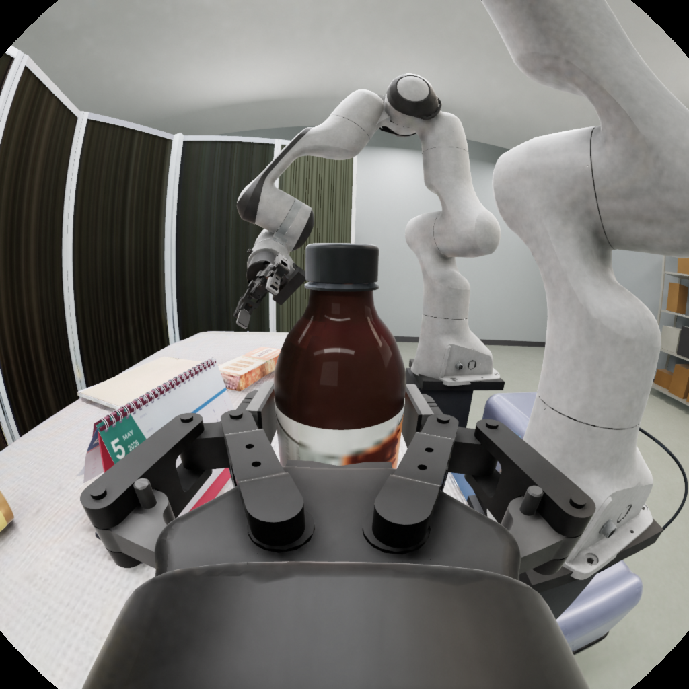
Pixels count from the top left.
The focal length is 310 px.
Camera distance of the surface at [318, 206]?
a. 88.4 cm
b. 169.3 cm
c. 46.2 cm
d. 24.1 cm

b. 169.3 cm

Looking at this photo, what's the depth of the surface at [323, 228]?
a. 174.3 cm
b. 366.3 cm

a. 174.3 cm

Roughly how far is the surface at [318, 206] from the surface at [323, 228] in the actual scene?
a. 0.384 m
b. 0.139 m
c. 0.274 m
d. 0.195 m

b. 0.139 m

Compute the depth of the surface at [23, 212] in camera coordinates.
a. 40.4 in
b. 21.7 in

b. 21.7 in

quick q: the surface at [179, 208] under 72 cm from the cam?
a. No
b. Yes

a. No

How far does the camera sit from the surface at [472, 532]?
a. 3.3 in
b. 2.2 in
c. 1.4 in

b. 2.2 in

